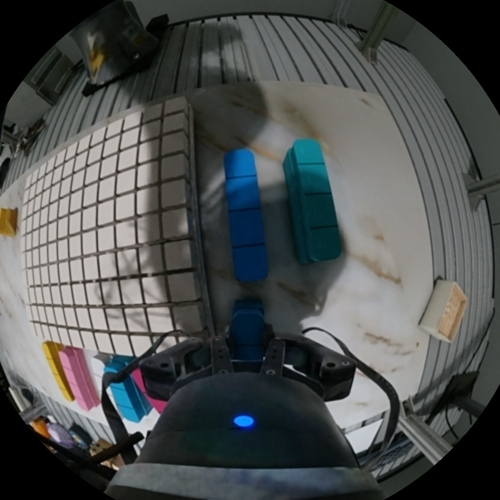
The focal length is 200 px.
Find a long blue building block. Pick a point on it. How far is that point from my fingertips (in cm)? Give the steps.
Where the fingertips would meet: pixel (248, 334), depth ≈ 19.0 cm
Long blue building block: pixel (246, 210), depth ≈ 16.9 cm
Forward = object depth - fingertip depth = 16.9 - 19.0 = -2.1 cm
Right of the fingertips ≈ -0.2 cm
Down from the fingertips ≈ -12.2 cm
Distance = √(forward² + right² + down²) = √((-2.1)² + (-0.2)² + (-12.2)²) = 12.4 cm
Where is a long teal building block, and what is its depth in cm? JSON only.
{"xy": [316, 187], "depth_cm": 17.1}
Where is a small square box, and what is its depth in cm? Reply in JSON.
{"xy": [447, 316], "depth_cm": 18.7}
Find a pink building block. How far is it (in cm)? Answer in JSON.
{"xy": [70, 354], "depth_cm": 18.6}
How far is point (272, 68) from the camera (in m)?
0.26
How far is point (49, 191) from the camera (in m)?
0.19
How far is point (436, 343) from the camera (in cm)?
22.1
